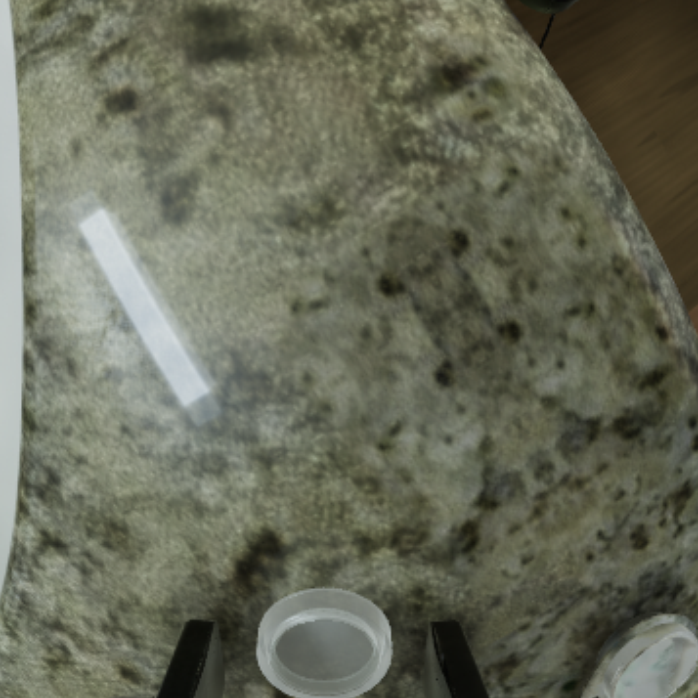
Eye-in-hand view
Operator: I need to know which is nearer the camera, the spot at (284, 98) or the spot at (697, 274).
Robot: the spot at (284, 98)
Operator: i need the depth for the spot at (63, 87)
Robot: approximately 0.099 meters
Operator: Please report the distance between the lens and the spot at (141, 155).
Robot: approximately 0.103 meters
